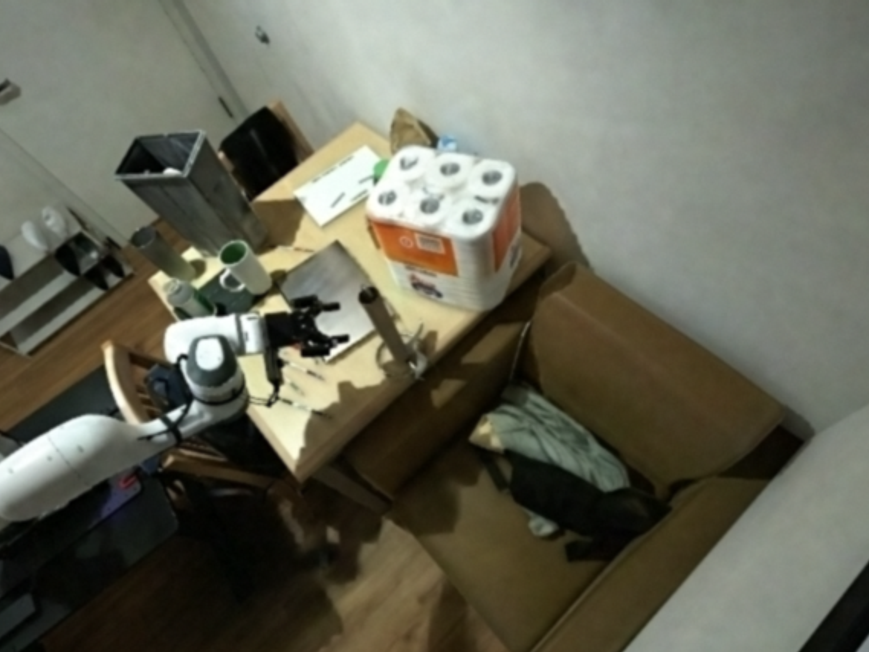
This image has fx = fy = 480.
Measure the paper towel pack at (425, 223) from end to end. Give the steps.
True size ≈ 39.0 cm
Opposite edges: (366, 213), (520, 240)
Size in the image = sqrt((520 - 366)^2 + (240 - 213)^2) = 156 px
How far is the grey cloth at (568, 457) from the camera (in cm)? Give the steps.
True size ≈ 37.5 cm
Opposite edges: (500, 403), (611, 491)
Size in the image = sqrt((611 - 500)^2 + (491 - 403)^2) = 142 px
Depth = focal length * true size / size in the image = 480 * 37.5 / 142 = 126.8 cm
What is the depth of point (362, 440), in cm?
126.1
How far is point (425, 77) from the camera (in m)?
1.217
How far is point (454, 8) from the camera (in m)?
0.973
